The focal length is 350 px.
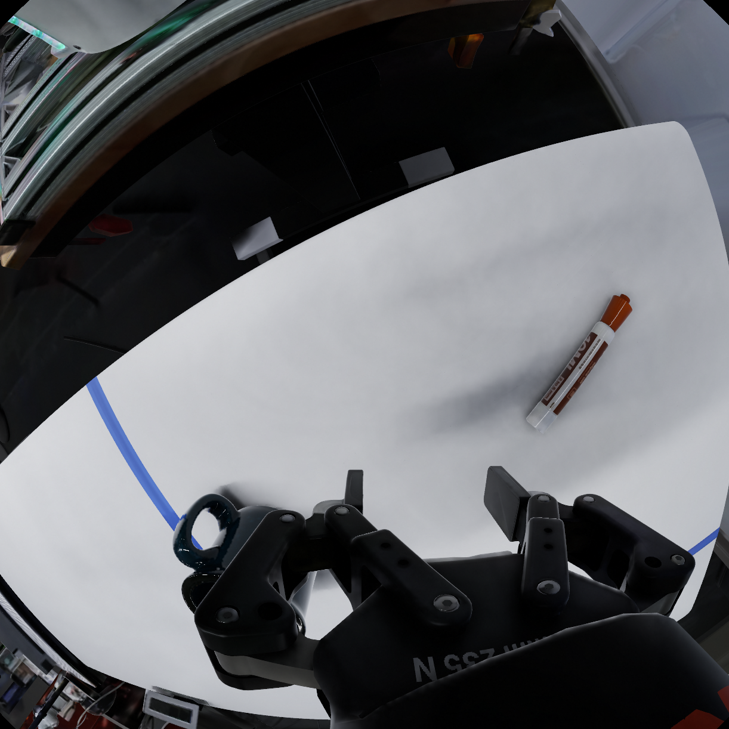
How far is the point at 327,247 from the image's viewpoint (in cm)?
22.3

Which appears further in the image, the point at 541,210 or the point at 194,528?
the point at 194,528

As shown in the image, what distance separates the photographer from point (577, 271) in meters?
0.210

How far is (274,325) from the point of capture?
9.43 inches

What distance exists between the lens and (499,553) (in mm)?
89

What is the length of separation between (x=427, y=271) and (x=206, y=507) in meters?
0.252

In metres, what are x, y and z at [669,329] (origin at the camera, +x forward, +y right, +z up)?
(0.210, 0.257, 0.031)

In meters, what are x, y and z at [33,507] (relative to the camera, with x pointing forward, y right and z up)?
(0.355, -0.564, -0.239)

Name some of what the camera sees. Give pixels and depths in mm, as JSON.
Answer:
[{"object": "orange brown marker", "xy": [571, 385], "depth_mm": 213}]

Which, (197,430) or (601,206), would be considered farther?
(197,430)

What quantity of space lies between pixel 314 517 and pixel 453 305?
0.539 feet

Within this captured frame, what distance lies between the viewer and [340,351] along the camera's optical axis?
0.240 metres

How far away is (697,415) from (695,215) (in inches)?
7.47

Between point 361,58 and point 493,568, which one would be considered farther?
point 361,58

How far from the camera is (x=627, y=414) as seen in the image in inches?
9.12

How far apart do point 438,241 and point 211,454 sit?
249mm

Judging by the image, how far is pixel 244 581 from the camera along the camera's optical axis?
72 millimetres

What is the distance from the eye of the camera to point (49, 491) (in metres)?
0.331
